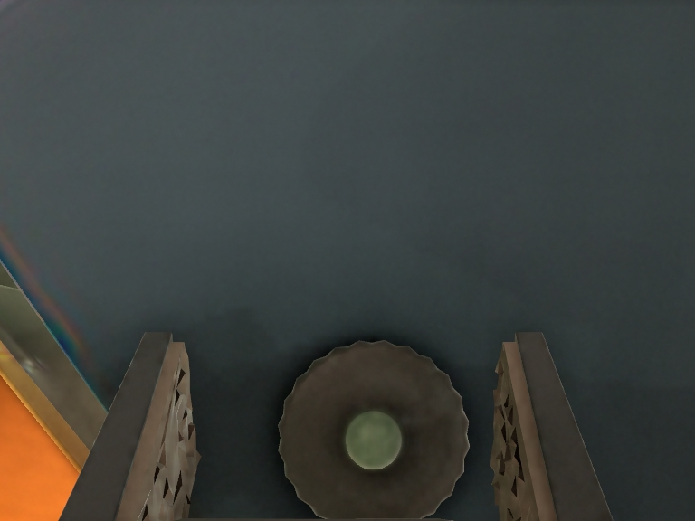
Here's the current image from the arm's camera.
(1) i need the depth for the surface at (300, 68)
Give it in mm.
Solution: 204
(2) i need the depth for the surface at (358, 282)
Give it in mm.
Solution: 199
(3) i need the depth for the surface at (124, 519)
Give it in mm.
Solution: 122
